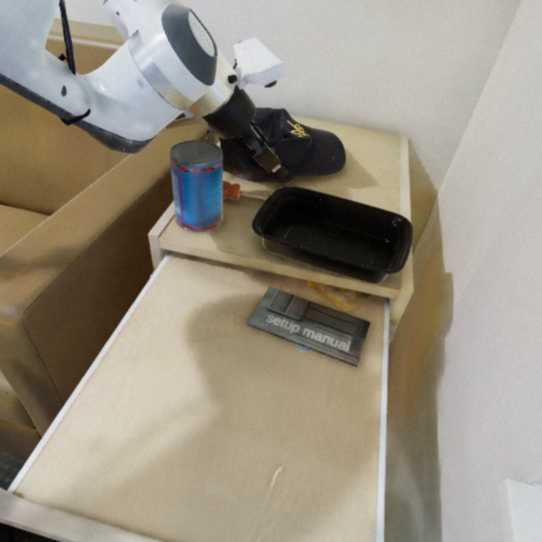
Looking through the camera, the blue can at <204, 158> is about 564 mm away.
The dark flat rectangle at <346, 331> lies at roughly 543 mm from the camera.
The distance between the camera and the black tray at <308, 240> comes out to 625 mm.
Between the open wooden drawer at <266, 443> and the spot at <114, 275>, the lens is nearest to the open wooden drawer at <266, 443>.
The range from the camera to the spot at <140, 169> is 820 mm.
The camera sees the spot at <2, 525> at a depth of 863 mm.
Comparing how far the spot at <324, 453> and the spot at <43, 212> are from the camera, the farther is the spot at <43, 212>.
Of the spot at <308, 299> and the spot at <127, 52>, the one in front from the camera's view is the spot at <127, 52>.
